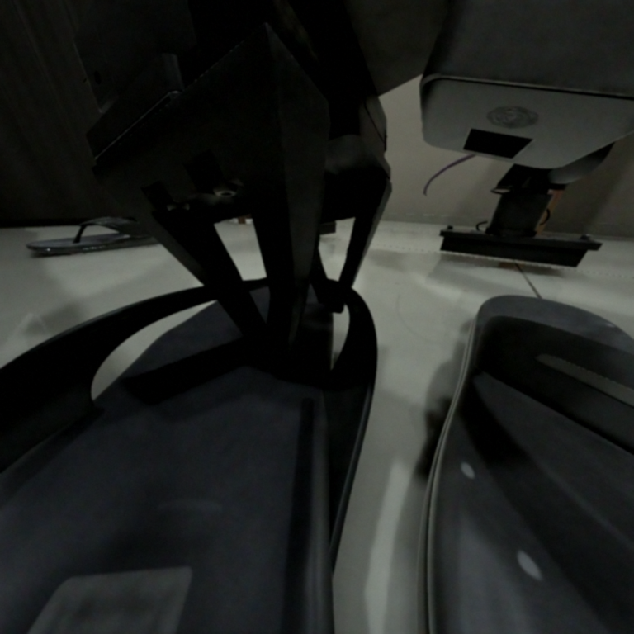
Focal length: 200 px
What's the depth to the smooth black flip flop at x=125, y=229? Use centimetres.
38.0
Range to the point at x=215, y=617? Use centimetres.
3.6
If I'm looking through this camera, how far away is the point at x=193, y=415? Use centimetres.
7.4
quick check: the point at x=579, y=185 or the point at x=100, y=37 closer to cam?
point at x=100, y=37
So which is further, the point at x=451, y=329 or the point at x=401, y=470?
point at x=451, y=329
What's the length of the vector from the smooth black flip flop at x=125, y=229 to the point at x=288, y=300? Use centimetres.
50.4
